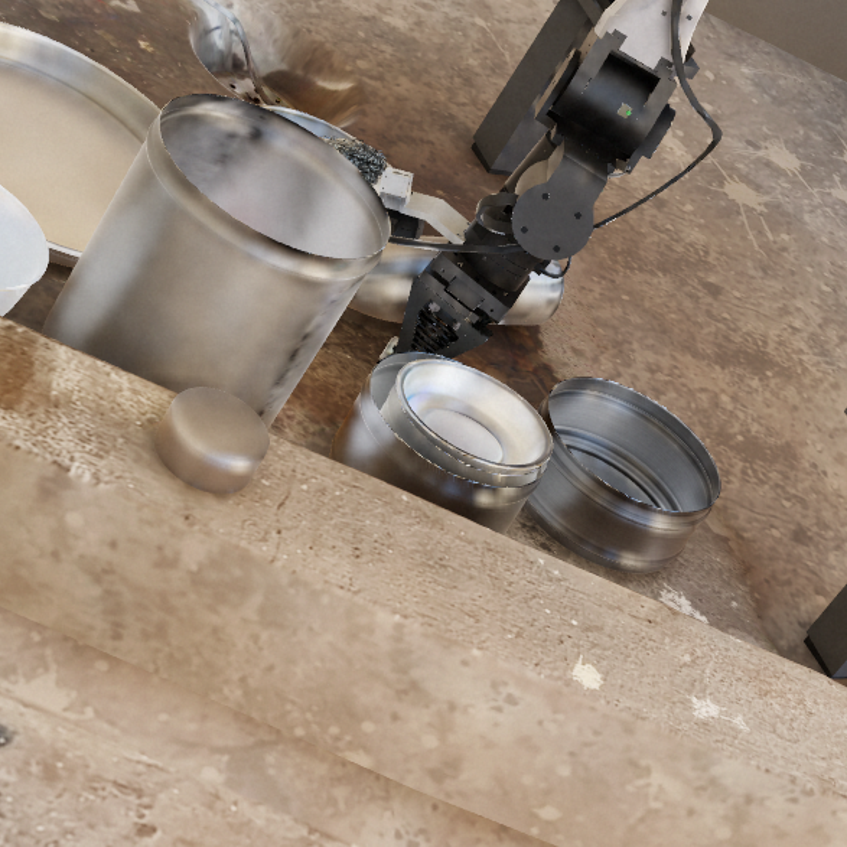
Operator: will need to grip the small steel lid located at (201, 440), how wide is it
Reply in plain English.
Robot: Close to 0.06 meters.
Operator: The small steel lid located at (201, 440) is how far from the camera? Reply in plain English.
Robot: 1.47 meters from the camera.
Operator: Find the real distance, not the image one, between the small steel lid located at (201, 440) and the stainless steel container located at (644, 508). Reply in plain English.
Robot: Approximately 0.40 meters.
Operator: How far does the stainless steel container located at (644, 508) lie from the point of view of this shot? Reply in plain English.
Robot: Roughly 1.74 meters from the viewpoint.
